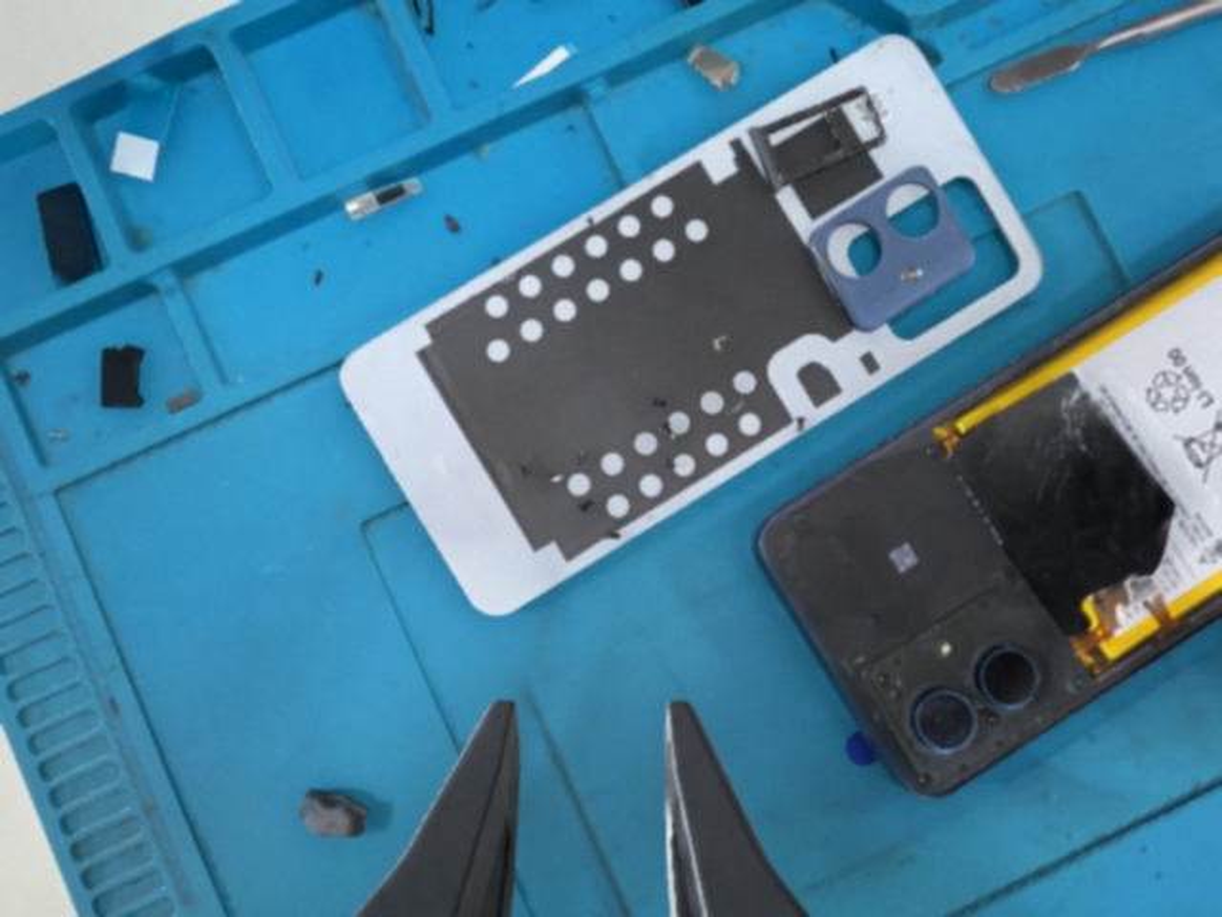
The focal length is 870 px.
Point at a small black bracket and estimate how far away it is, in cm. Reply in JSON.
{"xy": [119, 363], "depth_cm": 20.6}
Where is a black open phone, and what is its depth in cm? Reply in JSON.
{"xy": [1106, 495], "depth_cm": 19.4}
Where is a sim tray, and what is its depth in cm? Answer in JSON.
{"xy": [766, 157], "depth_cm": 20.7}
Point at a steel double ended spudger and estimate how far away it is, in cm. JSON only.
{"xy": [1011, 75], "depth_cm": 21.5}
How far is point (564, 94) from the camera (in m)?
0.210
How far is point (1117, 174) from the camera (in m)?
0.216
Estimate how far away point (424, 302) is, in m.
0.209
